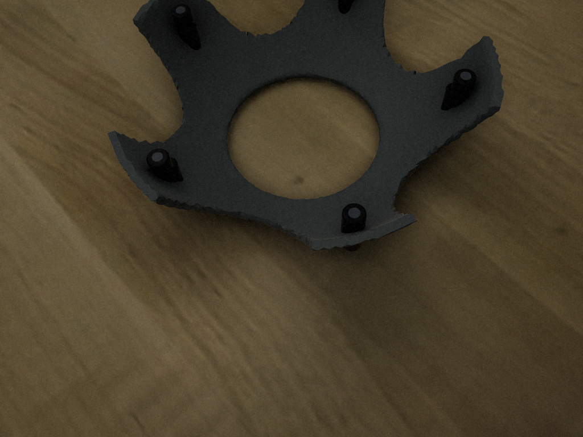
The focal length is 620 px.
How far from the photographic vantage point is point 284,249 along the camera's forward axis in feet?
0.618

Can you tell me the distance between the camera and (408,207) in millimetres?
193

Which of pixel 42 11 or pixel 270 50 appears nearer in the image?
pixel 270 50

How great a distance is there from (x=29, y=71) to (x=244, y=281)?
4.63 inches

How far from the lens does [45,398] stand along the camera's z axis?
169 mm

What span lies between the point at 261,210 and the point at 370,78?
0.209ft

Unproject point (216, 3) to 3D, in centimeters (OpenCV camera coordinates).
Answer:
(-2.9, -8.4, 24.0)

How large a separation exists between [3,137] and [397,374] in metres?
0.153

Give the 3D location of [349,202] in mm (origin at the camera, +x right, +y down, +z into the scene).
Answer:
(18, -5, 186)

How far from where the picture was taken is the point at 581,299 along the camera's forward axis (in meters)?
0.177

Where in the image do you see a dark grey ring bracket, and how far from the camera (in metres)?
(349, 34), 0.213 metres

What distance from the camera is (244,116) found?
213 mm

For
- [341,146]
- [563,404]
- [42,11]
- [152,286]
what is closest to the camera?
[563,404]

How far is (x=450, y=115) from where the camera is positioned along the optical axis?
0.614 ft

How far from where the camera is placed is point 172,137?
0.192 m

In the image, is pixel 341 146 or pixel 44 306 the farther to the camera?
pixel 341 146

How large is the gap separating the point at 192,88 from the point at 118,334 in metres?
0.083

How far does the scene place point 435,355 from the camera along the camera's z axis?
0.171m
